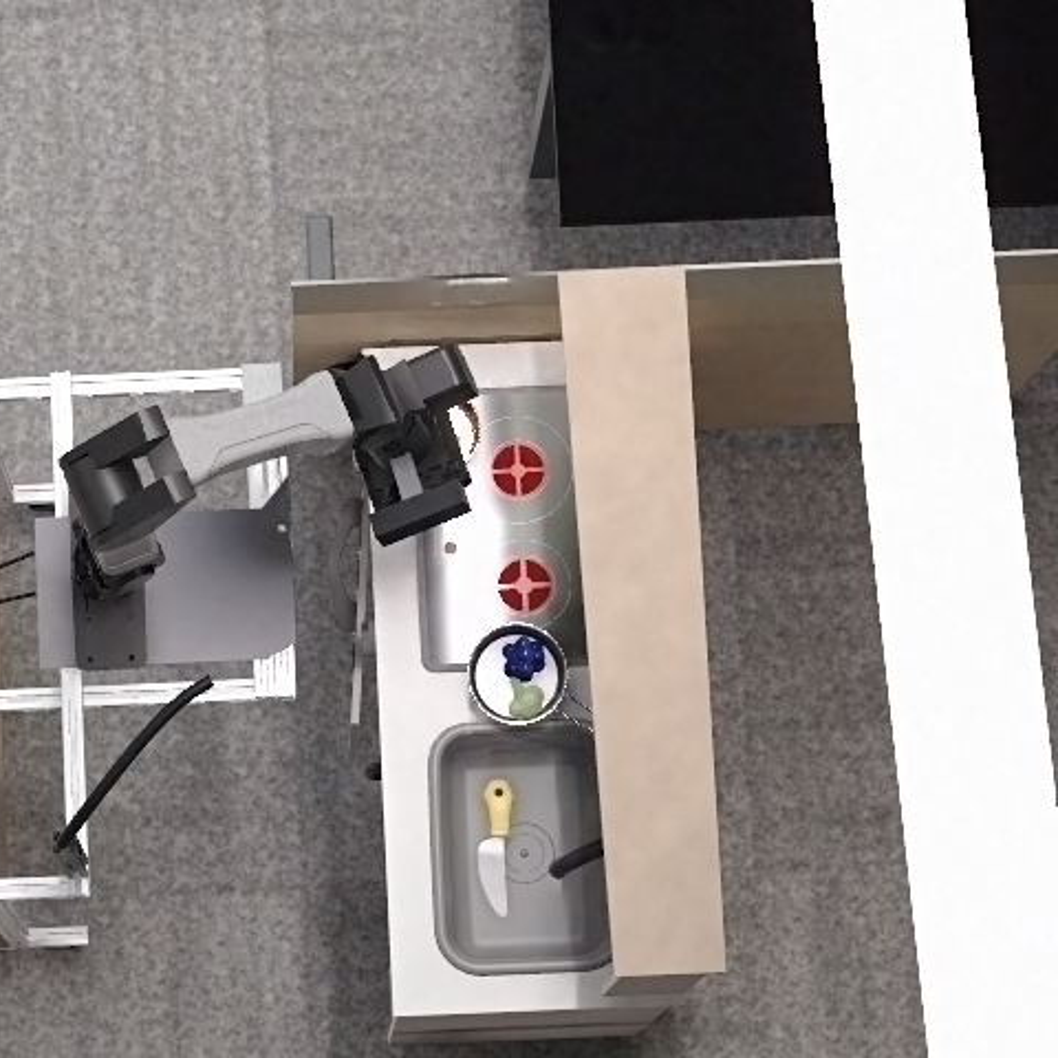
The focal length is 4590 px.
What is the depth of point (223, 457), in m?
4.07
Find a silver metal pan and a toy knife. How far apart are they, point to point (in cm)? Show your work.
Silver metal pan: pixel (488, 664), depth ≈ 446.2 cm
Toy knife: pixel (494, 803), depth ≈ 449.5 cm
Offset across the image ≈ 13.7 cm
Depth offset = 449.5 − 446.2 = 3.3 cm
Distance = √(offset across the image² + depth offset²) = √(13.7² + 3.3²) = 14.1 cm
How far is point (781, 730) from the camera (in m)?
5.13
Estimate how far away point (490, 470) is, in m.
4.50
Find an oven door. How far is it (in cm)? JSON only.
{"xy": [353, 510], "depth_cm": 464.8}
